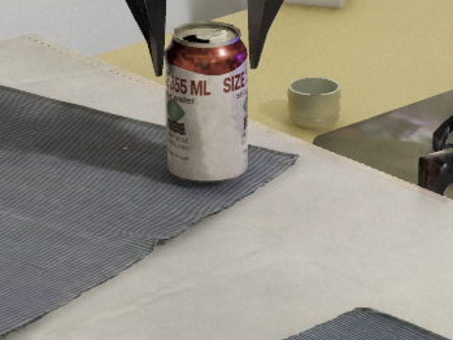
The distance of the placemat @ <0, 226> from the cup @ <306, 110> is about 1.04 m.
For the cup @ <306, 110>, the width is 0.06 m.
Weighing the placemat @ <0, 226> against the cup @ <306, 110> for camera distance, the nearer is the placemat.
